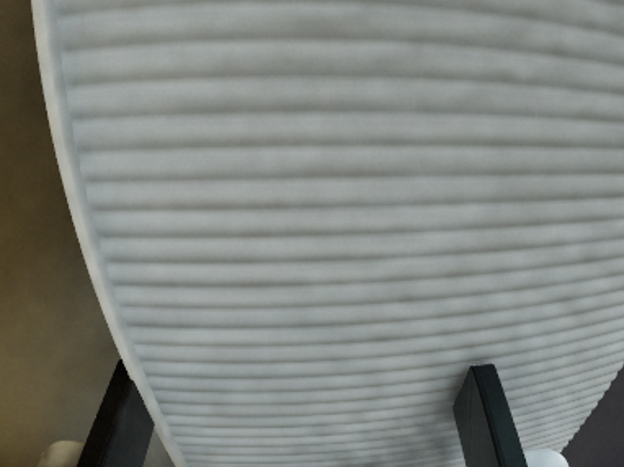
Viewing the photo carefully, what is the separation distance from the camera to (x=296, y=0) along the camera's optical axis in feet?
0.203

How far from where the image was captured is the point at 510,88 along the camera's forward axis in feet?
0.236

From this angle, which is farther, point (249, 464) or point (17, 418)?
point (249, 464)

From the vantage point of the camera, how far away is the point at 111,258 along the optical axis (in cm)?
8.6

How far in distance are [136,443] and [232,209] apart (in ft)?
0.233

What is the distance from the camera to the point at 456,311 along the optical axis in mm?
100

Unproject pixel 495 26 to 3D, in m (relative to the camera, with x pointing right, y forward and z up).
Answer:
(0.032, 0.065, 0.035)

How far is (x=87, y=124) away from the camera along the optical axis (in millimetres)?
70

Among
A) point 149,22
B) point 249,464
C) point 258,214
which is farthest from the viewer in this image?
point 249,464

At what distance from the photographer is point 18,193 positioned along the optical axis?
4.09 inches

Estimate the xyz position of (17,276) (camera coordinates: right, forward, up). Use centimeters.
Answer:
(-8.4, 10.5, -1.5)

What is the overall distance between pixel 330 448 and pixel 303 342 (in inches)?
2.17

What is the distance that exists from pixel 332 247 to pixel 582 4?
0.069m

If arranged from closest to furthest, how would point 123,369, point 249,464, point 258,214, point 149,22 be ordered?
point 149,22
point 258,214
point 123,369
point 249,464

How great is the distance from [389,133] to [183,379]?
8.2 centimetres

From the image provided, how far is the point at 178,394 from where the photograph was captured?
113 mm

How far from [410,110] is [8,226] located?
107 mm

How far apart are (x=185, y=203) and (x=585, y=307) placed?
0.349 ft

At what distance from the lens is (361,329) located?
10.1 centimetres

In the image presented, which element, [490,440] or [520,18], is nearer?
[520,18]

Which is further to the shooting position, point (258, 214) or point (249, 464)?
point (249, 464)

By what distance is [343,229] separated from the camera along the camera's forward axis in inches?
3.36

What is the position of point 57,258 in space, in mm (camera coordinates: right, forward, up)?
(-81, 125, -11)
